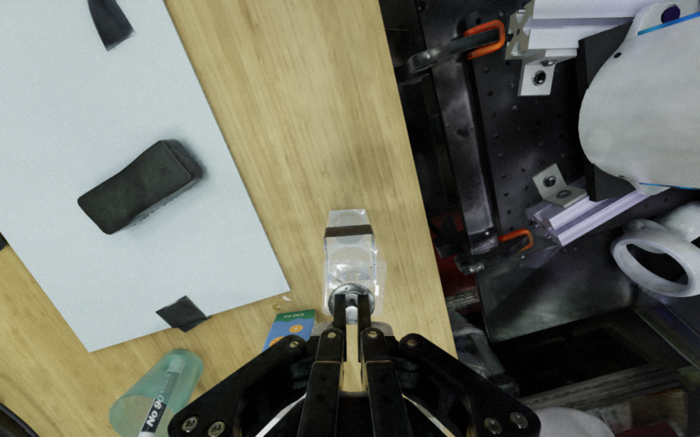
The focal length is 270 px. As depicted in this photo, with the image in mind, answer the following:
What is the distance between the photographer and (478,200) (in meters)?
0.372

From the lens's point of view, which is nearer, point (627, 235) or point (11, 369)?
point (627, 235)

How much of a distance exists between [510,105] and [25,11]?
1.688 feet

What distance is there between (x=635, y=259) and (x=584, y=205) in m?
0.164

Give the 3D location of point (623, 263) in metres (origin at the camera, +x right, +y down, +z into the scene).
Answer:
(0.380, 0.063, 0.381)

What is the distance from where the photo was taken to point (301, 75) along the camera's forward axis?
0.969ft

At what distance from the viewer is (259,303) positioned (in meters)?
0.372

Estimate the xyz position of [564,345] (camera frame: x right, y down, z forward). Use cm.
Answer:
(99.3, 58.9, 126.8)

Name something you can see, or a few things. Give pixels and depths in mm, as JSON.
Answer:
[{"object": "black block", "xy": [138, 182], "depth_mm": 289}]

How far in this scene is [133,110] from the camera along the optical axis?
0.973 feet

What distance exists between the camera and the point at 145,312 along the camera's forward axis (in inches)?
14.40

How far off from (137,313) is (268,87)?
0.340 meters

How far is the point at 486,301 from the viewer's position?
41.9 cm

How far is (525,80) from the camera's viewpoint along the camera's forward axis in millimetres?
309

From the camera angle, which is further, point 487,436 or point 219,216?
point 219,216

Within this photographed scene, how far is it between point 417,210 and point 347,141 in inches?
4.71

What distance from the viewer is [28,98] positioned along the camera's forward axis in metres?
0.290

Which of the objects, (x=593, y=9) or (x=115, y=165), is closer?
(x=593, y=9)
